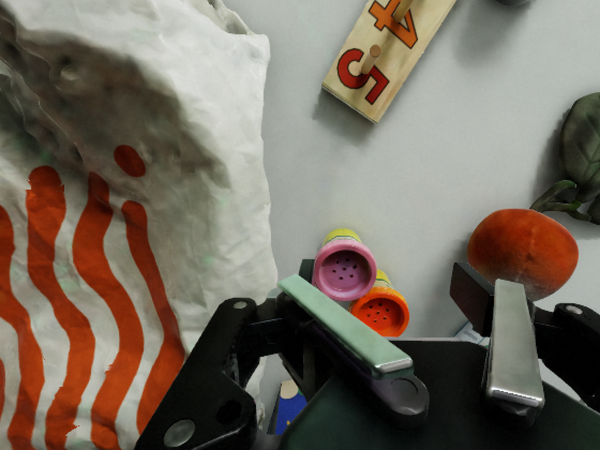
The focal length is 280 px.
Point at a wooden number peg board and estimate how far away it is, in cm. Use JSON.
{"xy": [392, 41], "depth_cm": 20.6}
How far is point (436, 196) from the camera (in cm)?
25.6
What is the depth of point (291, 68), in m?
0.22
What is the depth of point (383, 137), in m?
0.24
